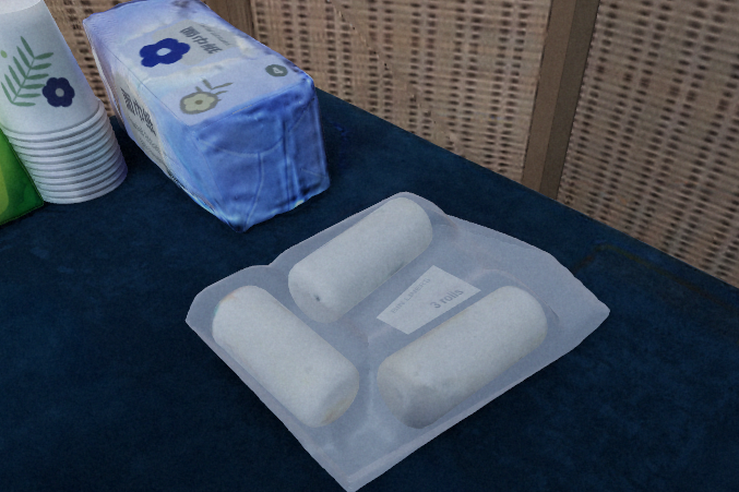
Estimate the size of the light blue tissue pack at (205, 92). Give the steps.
Physical span ≈ 23.3 cm
Edges: (117, 4), (310, 197)
Apparent span = √((310 − 117)² + (197 − 4)²) = 273 px
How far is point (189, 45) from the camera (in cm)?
45.1
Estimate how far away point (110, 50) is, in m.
0.447
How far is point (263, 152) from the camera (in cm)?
42.5
